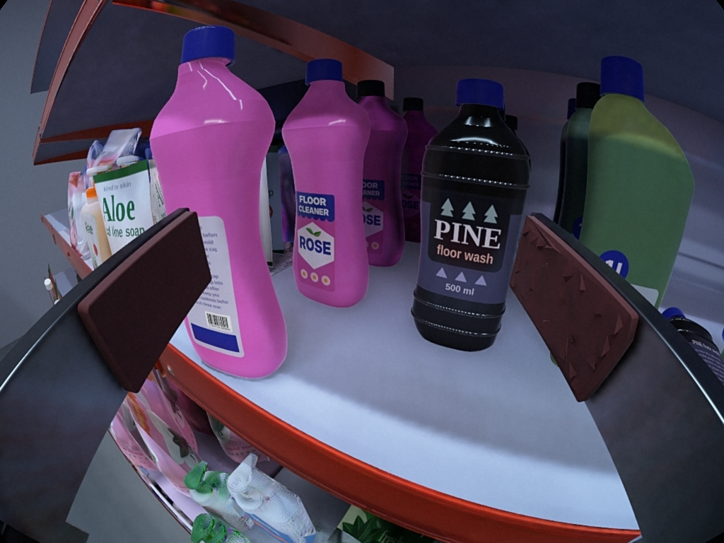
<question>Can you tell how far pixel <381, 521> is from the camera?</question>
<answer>29.3 centimeters</answer>
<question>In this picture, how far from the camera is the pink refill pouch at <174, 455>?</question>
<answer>29.7 centimeters</answer>
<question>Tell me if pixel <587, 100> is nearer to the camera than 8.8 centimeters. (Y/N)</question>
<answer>N</answer>
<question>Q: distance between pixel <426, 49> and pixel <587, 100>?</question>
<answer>26.5 centimeters</answer>
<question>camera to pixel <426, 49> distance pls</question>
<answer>36.1 centimeters</answer>
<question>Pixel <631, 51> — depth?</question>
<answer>17.9 centimeters</answer>
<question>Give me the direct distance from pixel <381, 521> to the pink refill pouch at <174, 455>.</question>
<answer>27.7 centimeters</answer>
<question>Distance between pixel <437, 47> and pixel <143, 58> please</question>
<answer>40.7 centimeters</answer>
